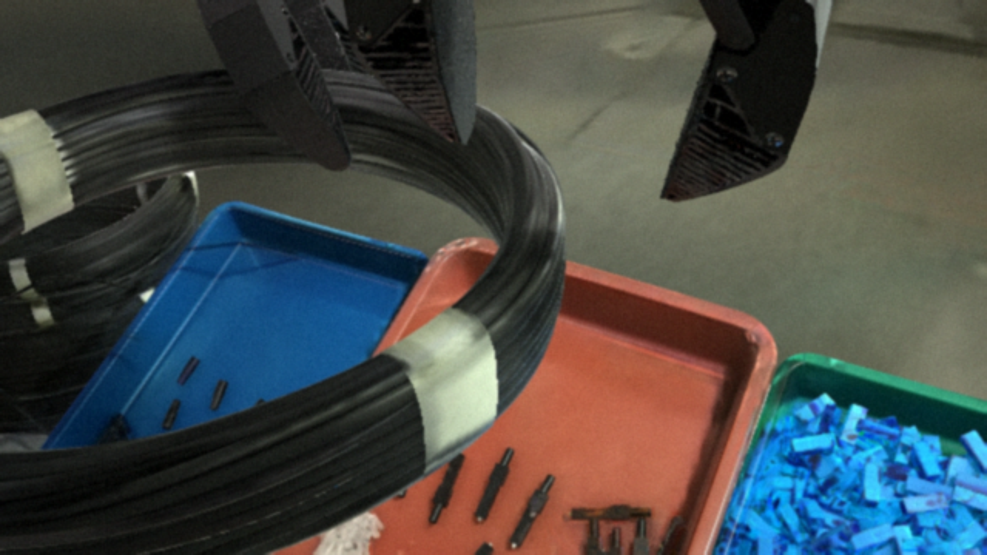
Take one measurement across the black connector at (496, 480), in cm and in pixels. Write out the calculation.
Real span: about 5.5 cm
Edge pixels: (479, 520), (510, 448)
Apparent span = sqrt((510 - 479)^2 + (520 - 448)^2) = 78 px
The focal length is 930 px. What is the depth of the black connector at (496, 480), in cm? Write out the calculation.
Depth = focal length * real span / apparent span = 930 * 5.5 / 78 = 65.6 cm
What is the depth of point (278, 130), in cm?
40.2
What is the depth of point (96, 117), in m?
0.41
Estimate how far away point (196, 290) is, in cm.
81.2
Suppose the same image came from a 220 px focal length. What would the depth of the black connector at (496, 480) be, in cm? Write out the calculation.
Depth = focal length * real span / apparent span = 220 * 5.5 / 78 = 15.5 cm
